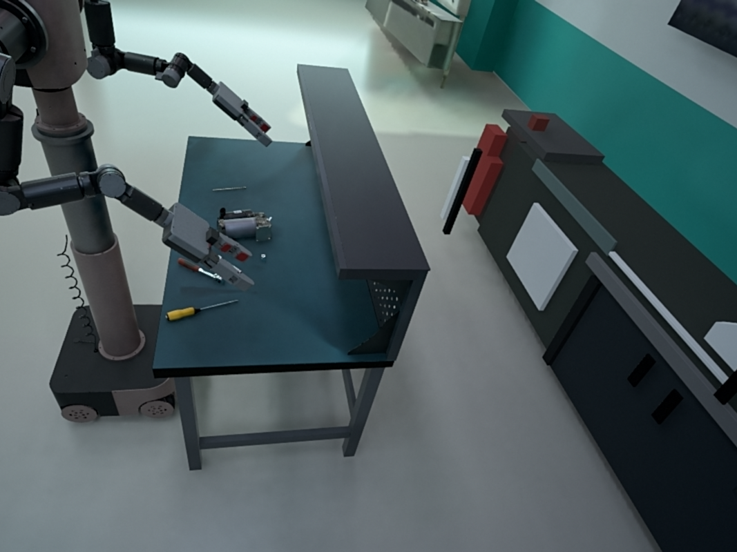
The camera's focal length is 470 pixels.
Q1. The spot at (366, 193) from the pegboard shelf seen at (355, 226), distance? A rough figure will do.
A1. 0.2 m

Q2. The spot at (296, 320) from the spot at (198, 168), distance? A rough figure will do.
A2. 1.1 m

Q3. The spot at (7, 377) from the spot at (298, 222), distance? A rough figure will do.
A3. 1.5 m

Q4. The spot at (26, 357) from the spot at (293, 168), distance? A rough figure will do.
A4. 1.6 m

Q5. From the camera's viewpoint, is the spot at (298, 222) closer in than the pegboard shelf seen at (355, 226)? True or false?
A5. false

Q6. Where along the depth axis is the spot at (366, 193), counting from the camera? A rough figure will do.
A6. 1.5 m

